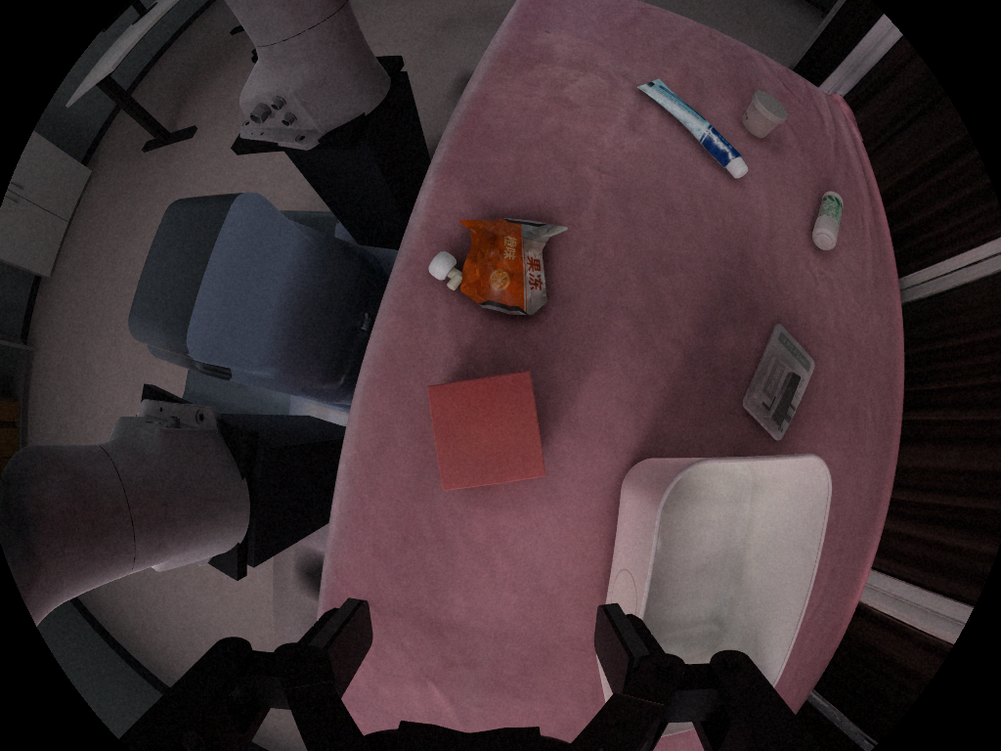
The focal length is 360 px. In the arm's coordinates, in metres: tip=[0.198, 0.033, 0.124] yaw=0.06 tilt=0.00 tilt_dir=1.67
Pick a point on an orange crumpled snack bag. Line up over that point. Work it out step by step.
Orange crumpled snack bag: at (489, 279)
Going straight down, the gripper lands at: (492, 506)
Gap right in the picture ≈ -0.003 m
Gap up in the picture ≈ 0.191 m
Picture right, in the arm's axes = (cos(yaw), sin(yaw)) = (cos(0.06), sin(0.06)) = (0.998, 0.060)
Picture up, in the arm's axes = (-sin(yaw), cos(yaw)) = (-0.060, 0.998)
Move = gap right × picture right + gap up × picture up = -0.003 × (0.998, 0.060) + 0.191 × (-0.060, 0.998) = (-0.014, 0.190) m
Target = tip + move = (0.198, 0.033) + (-0.014, 0.190) = (0.184, 0.223) m
Length of the move = √((-0.014)² + 0.190²) = 0.191 m
Lined up before the move (within 0.02 m)? 0.191 ≥ 0.02, so no
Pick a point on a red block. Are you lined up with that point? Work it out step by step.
Red block: at (484, 420)
Going straight down, the gripper lands at: (492, 506)
Gap right in the picture ≈ -0.004 m
Gap up in the picture ≈ 0.076 m
Picture right, in the arm's axes = (cos(yaw), sin(yaw)) = (cos(0.06), sin(0.06)) = (0.998, 0.060)
Picture up, in the arm's axes = (-sin(yaw), cos(yaw)) = (-0.060, 0.998)
Move = gap right × picture right + gap up × picture up = -0.004 × (0.998, 0.060) + 0.076 × (-0.060, 0.998) = (-0.009, 0.076) m
Target = tip + move = (0.198, 0.033) + (-0.009, 0.076) = (0.189, 0.109) m
Length of the move = √((-0.009)² + 0.076²) = 0.077 m
Lined up (within 0.02 m)? 0.077 ≥ 0.02, so no
